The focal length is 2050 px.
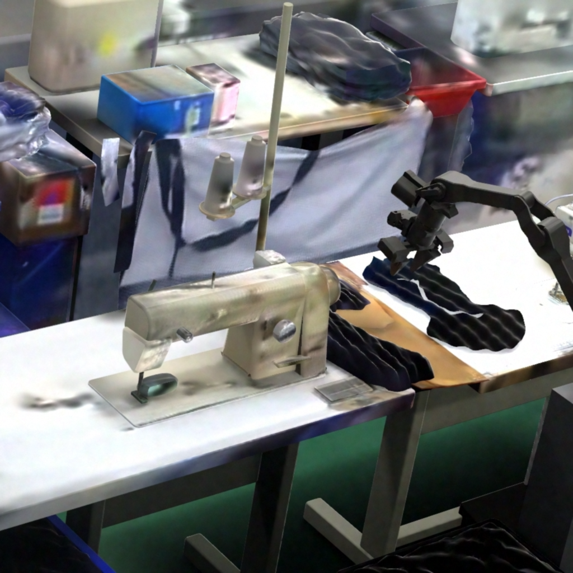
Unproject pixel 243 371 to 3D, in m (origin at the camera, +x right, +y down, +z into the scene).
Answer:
(-0.088, 0.175, 4.202)

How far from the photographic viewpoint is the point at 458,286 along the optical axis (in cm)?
469.6

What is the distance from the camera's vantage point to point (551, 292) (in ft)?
15.628

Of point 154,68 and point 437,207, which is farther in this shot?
point 154,68

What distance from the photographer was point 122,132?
16.863 feet

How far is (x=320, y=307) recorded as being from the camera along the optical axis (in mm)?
4200

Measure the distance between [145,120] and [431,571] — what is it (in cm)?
142.8

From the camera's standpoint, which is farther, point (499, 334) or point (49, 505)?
point (499, 334)

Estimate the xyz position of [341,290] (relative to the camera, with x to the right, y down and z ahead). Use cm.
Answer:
(12.3, 0.8, 458.7)

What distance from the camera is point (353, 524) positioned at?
5.112m

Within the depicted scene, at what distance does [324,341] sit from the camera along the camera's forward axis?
13.898 ft

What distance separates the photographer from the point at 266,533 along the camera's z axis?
4606 millimetres

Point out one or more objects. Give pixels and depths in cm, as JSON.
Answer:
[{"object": "dark garments", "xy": [345, 73], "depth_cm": 555.0}, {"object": "black garment", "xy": [498, 324], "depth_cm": 456.3}, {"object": "pink box", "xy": [230, 88], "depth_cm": 523.1}]

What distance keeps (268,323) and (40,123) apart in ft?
3.721

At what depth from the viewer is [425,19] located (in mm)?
6220

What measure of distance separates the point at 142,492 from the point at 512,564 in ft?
2.631

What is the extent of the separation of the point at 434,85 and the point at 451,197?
1382mm

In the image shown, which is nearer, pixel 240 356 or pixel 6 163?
pixel 240 356
